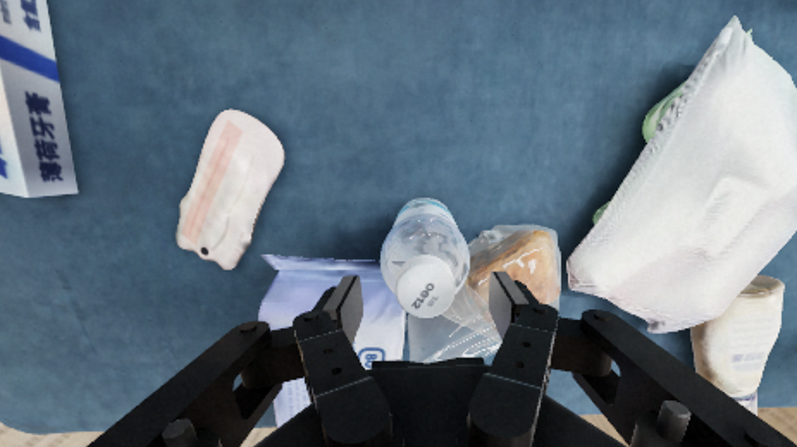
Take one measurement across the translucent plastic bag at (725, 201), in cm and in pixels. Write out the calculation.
True span ≈ 14.6 cm
Endpoints: (645, 148), (786, 241)
Span in pixels = √((786 - 645)² + (241 - 148)²) = 169 px
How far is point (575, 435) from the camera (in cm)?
6.3
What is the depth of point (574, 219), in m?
0.316
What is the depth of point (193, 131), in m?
0.282
